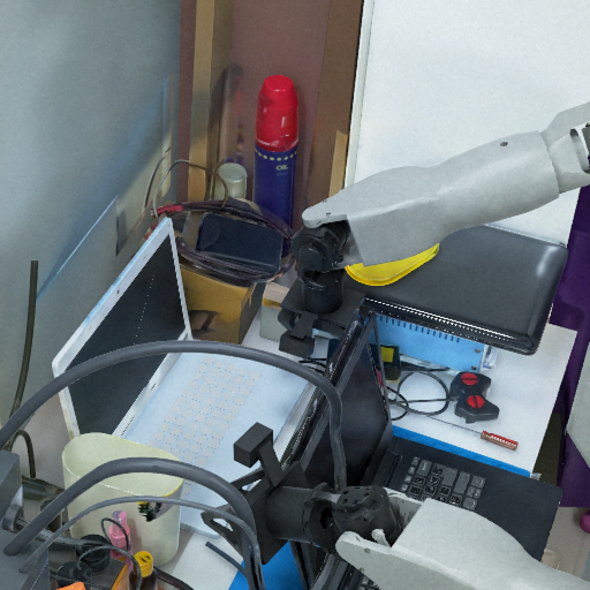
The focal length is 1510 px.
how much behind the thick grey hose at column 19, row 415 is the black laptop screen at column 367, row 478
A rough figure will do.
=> around 0.4 meters
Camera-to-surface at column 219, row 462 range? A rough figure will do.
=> around 2.1 meters
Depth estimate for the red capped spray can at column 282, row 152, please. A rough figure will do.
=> around 2.3 meters
